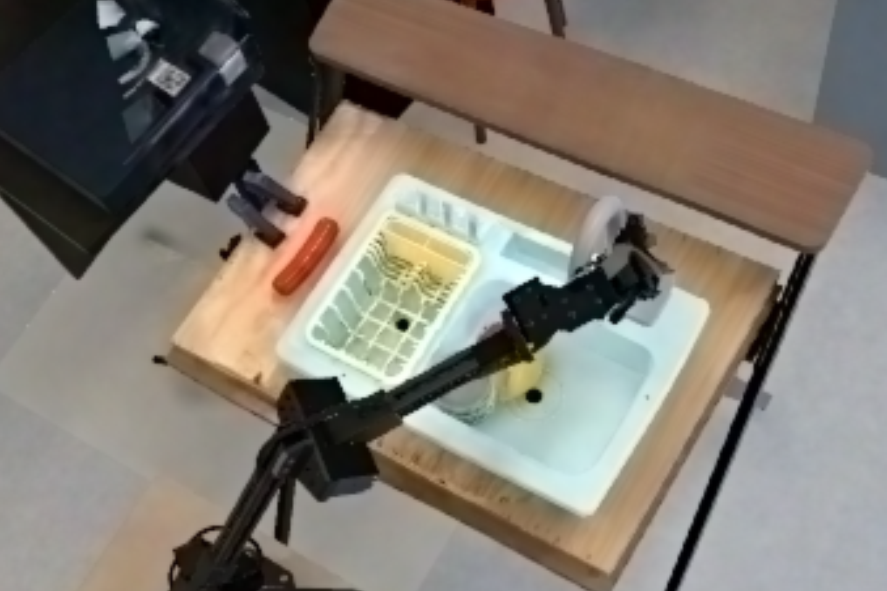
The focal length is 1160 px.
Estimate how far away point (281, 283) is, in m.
1.349
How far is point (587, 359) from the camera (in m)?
1.241
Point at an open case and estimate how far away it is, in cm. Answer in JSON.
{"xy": [153, 32], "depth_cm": 160.9}
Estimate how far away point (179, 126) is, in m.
1.577
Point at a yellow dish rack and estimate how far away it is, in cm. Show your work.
Pixel: (451, 257)
Edges: (346, 366), (437, 230)
Span in the image = √((437 - 346)² + (366 - 230)²) = 164 px
Physical span ≈ 18.3 cm
Depth = focal length × physical span / span in the image = 1160 × 18.3 / 164 = 129.4 cm
